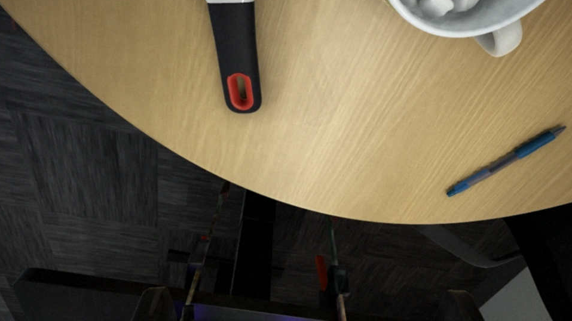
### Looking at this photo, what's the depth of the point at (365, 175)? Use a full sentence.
The camera depth at the point at (365, 175) is 367 millimeters.

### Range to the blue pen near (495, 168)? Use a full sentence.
The camera sees the blue pen near (495, 168) at a depth of 349 millimeters.

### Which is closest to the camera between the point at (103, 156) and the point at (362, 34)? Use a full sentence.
When the point at (103, 156) and the point at (362, 34) are compared by distance to the camera, the closer is the point at (362, 34).

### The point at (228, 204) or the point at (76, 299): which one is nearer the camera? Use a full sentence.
Measured from the camera, the closer of the point at (228, 204) and the point at (76, 299) is the point at (76, 299).

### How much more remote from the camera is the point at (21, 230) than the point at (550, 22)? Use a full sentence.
The depth gap between the point at (550, 22) and the farther point at (21, 230) is 1184 millimeters.

